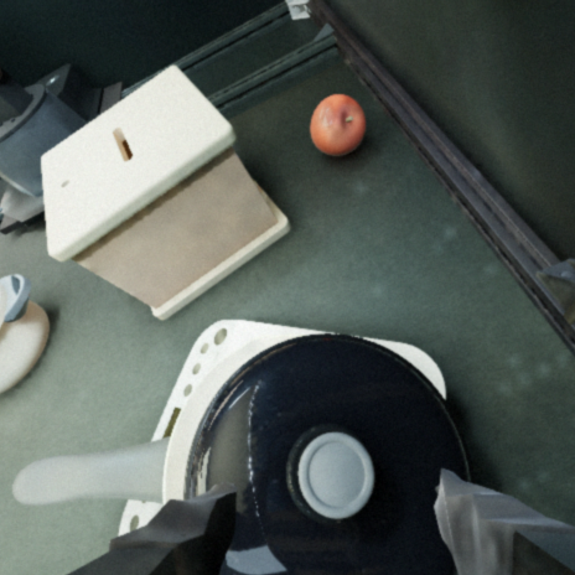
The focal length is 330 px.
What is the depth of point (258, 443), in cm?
13.0
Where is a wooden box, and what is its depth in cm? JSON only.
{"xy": [148, 185], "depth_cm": 21.4}
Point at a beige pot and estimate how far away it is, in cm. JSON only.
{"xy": [10, 331], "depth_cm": 30.3}
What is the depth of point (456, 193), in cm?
26.0
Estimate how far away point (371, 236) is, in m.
0.27
